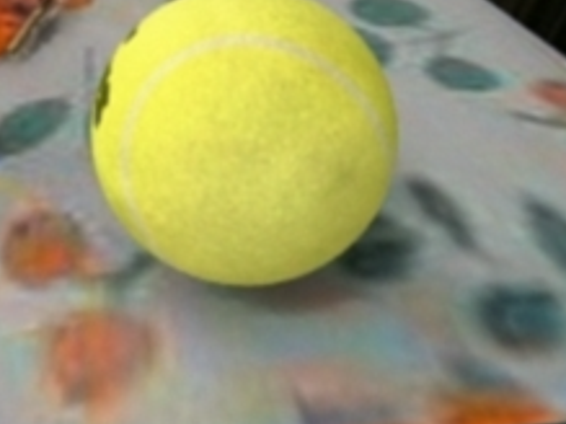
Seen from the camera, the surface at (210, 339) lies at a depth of 4.5 inches.
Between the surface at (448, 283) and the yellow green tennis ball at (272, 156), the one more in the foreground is the yellow green tennis ball at (272, 156).
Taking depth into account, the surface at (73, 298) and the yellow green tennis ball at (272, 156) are 2.7 inches apart.
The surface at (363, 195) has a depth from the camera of 3.6 inches.
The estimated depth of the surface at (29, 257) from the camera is 4.6 inches.
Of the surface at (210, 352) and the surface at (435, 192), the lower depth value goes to the surface at (210, 352).
